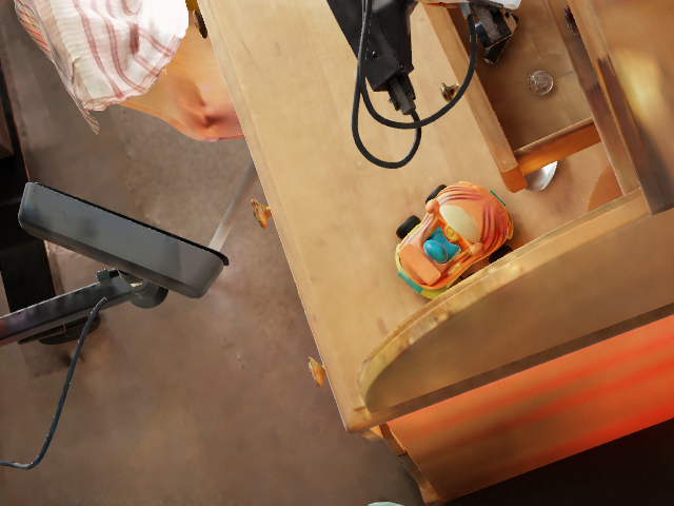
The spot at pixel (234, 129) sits 260 cm from the camera.
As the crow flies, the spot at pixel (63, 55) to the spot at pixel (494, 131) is 53 cm.
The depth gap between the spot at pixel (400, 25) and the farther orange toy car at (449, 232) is 36 cm.
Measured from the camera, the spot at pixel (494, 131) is 199 cm away.
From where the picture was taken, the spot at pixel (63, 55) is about 228 cm away.
